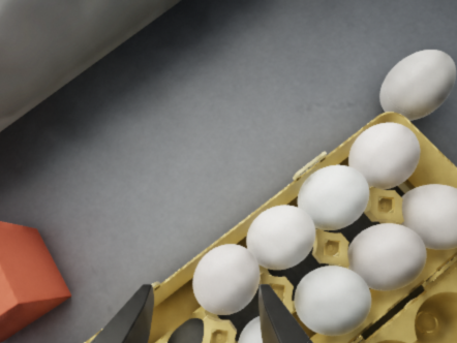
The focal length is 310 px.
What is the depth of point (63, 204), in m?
0.24
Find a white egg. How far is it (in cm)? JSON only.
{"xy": [269, 232], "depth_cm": 17.8}
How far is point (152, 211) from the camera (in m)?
0.24
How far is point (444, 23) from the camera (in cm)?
25.1
